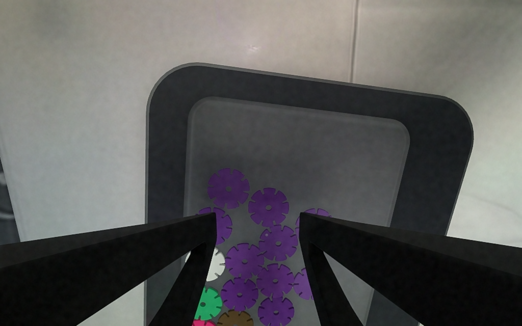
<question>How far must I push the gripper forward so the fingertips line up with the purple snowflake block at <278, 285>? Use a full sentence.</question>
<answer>The forward offset of the purple snowflake block at <278, 285> from the gripper's fingertips along the gripper's axis is 4.7 centimeters.</answer>
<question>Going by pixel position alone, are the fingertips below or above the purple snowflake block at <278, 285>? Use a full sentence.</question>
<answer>In the 2D image, the fingertips are above the purple snowflake block at <278, 285>.</answer>
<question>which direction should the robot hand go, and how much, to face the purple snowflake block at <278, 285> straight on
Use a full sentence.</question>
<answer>The alignment correction needed for the purple snowflake block at <278, 285> in the tool frame is 1.7 centimeters right and 8.4 centimeters down.</answer>
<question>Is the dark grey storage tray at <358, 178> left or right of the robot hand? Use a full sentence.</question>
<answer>To grasp the dark grey storage tray at <358, 178>, the jaws have to slide right.</answer>
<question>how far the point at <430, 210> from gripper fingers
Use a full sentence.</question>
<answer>The point at <430, 210> is located 12.0 centimeters from the end effector's fingertips.</answer>
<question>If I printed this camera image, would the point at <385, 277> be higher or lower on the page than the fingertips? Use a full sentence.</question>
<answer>The point at <385, 277> is lower in the camera image.</answer>
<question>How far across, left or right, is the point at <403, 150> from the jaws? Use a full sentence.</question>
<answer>The left/right displacement of the point at <403, 150> relative to the tool tip is 11.4 centimeters right.</answer>
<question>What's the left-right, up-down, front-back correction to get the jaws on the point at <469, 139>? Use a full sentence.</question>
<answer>Seen from the gripper's frame, the fingertips reach the point at <469, 139> by moving 12.3 centimeters right, 4.2 centimeters up and 2.1 centimeters forward.</answer>
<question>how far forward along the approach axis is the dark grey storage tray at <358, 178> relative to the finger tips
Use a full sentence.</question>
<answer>The remaining forward travel before the fingers are even with the dark grey storage tray at <358, 178> is 5.2 centimeters.</answer>
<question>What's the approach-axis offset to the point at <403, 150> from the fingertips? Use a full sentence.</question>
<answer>In the gripper's forward direction, the gap from the tips to the point at <403, 150> measures 5.3 centimeters.</answer>
